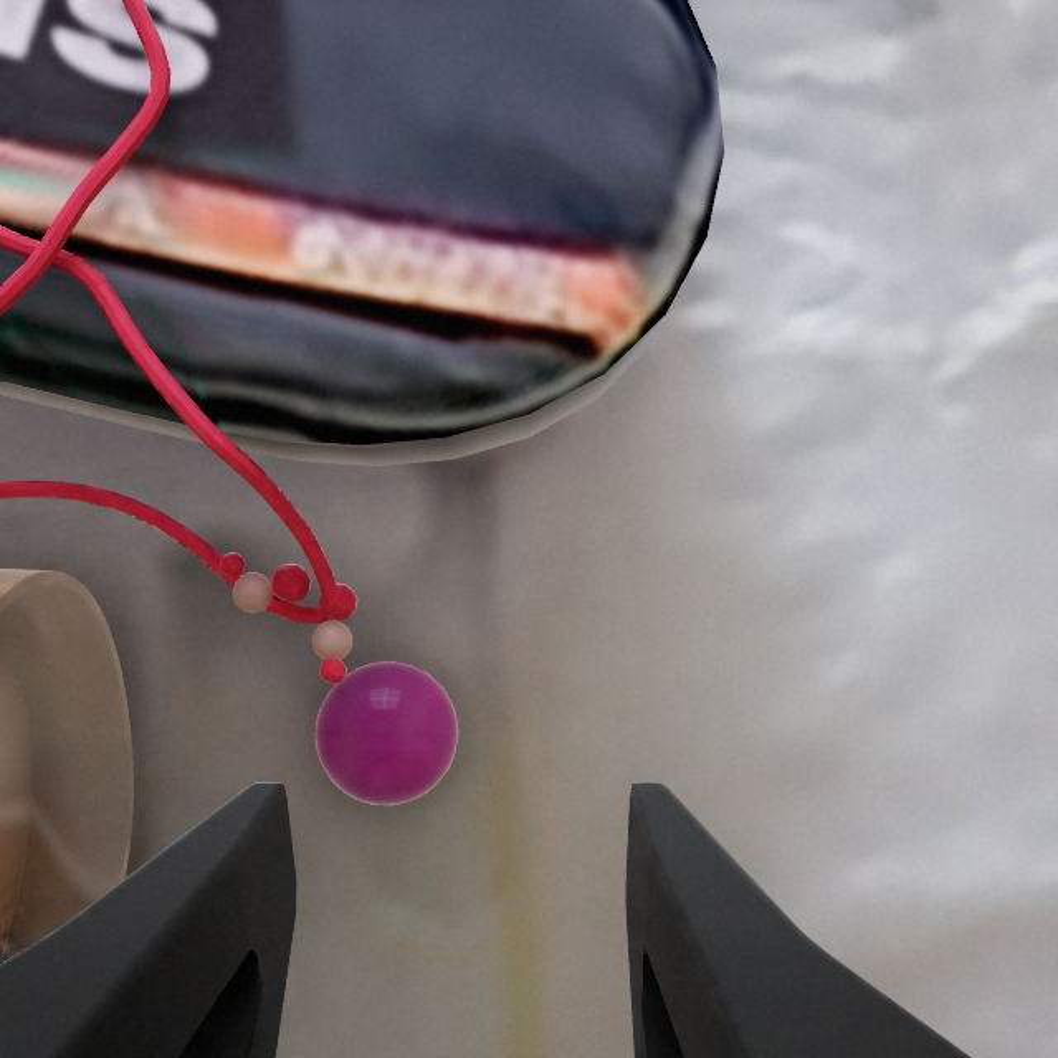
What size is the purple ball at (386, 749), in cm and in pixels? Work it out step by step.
Real size ≈ 1.9 cm
Endpoints: (386, 661), (386, 805)
Size in pixels = 805 − 661 = 144 px
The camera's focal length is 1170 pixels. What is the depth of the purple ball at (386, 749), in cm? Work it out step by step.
Distance from the camera = focal length × real size ÷ size in pixels = 1170 × 1.9 ÷ 144 = 15.4 cm
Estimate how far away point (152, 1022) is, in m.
0.071
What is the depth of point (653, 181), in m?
0.133
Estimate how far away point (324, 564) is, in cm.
13.8
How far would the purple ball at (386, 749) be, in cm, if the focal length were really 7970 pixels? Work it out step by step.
Distance from the camera = focal length × real size ÷ size in pixels = 7970 × 1.9 ÷ 144 = 105.2 cm
